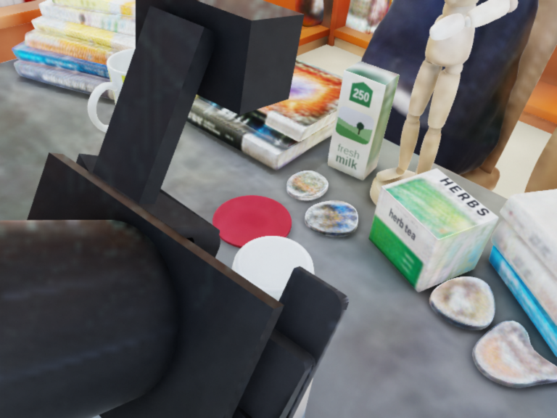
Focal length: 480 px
The distance from the camera to the milk carton seen at (367, 122) is 21.9 in.
The camera sees the wooden artist mannequin seen at (450, 48) at a depth of 17.5 in.
Along the camera's viewing axis, the spot at (452, 48) is 17.5 in out.
Comparing the spot at (390, 273) and the spot at (43, 375), the smaller distance from the camera belongs to the spot at (43, 375).
